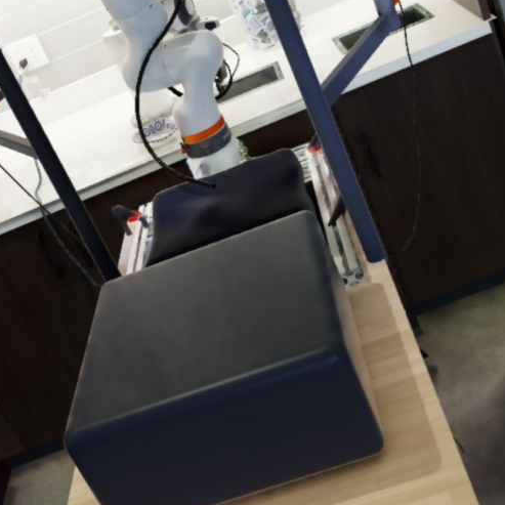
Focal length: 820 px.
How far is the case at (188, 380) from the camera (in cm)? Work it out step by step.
True span ≈ 43.7 cm
Edge pixels: (68, 418), (356, 327)
Span in the image = √((356 - 68)² + (418 - 327)²) = 302 px
Distance = focal length · true span / span in the image = 820 · 43.7 / 302 = 118.7 cm
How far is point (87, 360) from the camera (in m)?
1.291
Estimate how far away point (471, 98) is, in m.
2.260
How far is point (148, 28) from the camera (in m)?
1.809
